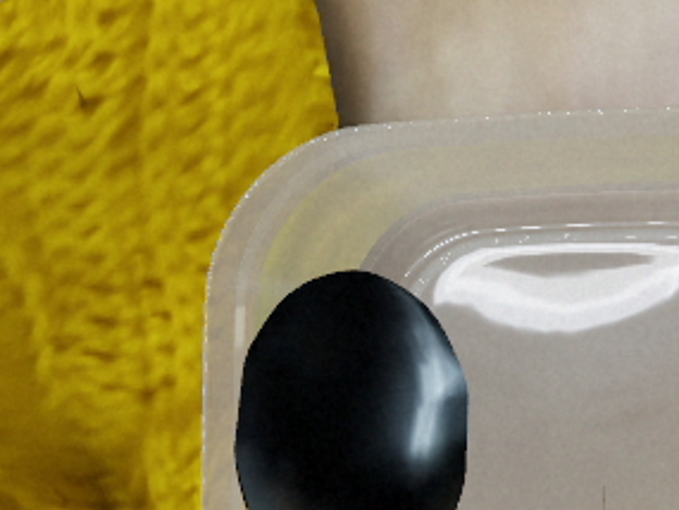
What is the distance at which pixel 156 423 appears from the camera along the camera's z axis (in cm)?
32.4

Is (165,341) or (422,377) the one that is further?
(165,341)

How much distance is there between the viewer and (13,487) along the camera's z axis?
1.017 feet

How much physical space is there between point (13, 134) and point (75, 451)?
6.7cm

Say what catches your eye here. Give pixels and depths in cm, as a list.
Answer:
- spoon (334, 399): 22.2 cm

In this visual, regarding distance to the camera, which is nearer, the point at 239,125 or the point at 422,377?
the point at 422,377

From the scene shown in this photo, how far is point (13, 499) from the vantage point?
308mm

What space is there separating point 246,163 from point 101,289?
40 millimetres

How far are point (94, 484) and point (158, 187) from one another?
6.3 cm

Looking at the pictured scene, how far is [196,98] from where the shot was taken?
0.324 meters

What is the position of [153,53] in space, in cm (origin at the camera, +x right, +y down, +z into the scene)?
(-3.9, -4.3, 33.1)

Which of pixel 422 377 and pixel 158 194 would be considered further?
pixel 158 194

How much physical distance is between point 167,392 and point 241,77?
0.066m

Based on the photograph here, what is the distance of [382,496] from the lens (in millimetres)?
215

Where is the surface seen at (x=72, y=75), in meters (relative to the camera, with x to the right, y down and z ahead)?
(-0.057, -0.038, 0.331)

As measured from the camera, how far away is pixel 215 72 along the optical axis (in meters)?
0.324

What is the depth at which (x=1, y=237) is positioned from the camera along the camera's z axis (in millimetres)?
318

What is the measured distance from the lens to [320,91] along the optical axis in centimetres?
31.7
